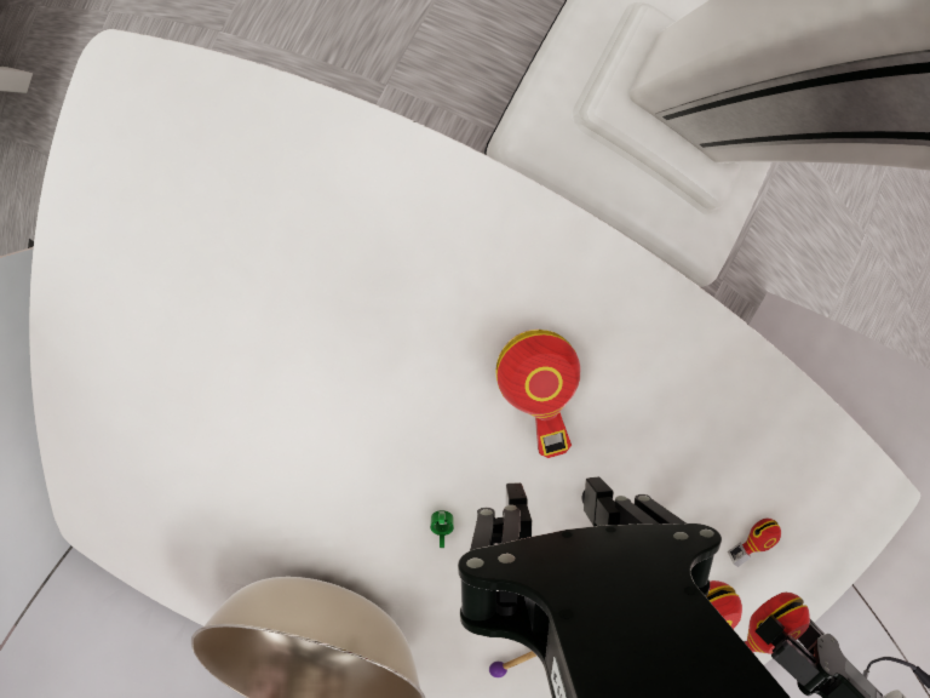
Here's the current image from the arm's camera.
1. Could you tell me how far to the left or right the spot at (419, 304) is from the fingers? Tell me briefly.
Roughly 0.068 m to the left.
2. am I lined up on the spot at (458, 439) to within 0.019 m
True or false?
False.
3. Left or right of the gripper: the smallest block near (757, 536)? Answer in a sentence.
The answer is right.
4. Fingertips: closer than 0.1 m to the block near (539, 388)? True or false?
True.
5. Is the spot at (50, 325) leftwards compared to the claw? True or false?
True.
6. distance camera the smallest block near (757, 536)
Answer in a sentence.
I'd say 0.322 m.
7. Vertical misalignment, gripper frame, to the smallest block near (757, 536): how much and which way? Answer in a sentence.
Offset is 0.129 m down.
8. From the fingertips, how far forward (along the gripper axis) is the spot at (419, 304)? Answer in a sentence.
The spot at (419, 304) is 0.074 m ahead.
